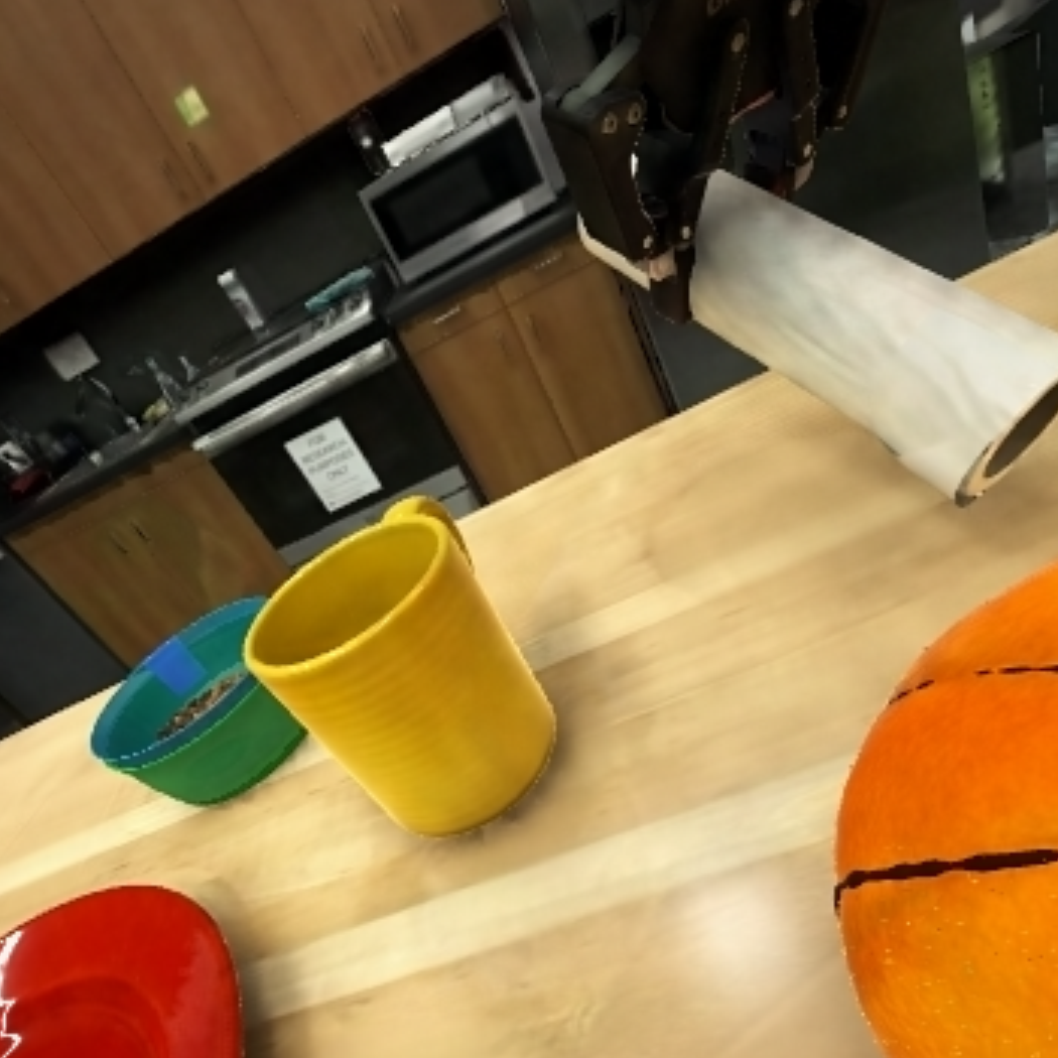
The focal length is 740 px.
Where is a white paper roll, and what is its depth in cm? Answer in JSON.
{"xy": [980, 403], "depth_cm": 23.0}
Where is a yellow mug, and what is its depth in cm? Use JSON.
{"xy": [448, 672], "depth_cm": 25.2}
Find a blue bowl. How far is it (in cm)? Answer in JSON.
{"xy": [210, 660], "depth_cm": 45.5}
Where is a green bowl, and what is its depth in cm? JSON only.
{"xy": [237, 742], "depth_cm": 36.5}
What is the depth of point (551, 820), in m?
0.276
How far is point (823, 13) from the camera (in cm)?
27.3
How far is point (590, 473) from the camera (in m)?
0.480
